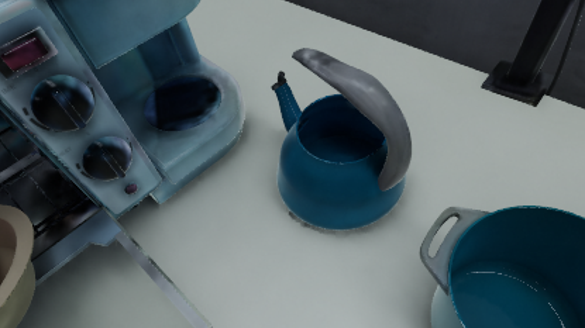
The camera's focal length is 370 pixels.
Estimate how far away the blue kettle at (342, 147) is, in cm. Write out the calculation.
Actual span ≈ 13.8 cm
Edges: (337, 59), (347, 229)
Span in the image = √((347 − 337)² + (229 − 59)²) = 170 px
Depth = focal length × actual span ÷ span in the image = 370 × 13.8 ÷ 170 = 30.0 cm
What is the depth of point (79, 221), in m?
0.32
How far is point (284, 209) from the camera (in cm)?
36.0
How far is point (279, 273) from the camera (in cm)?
32.5
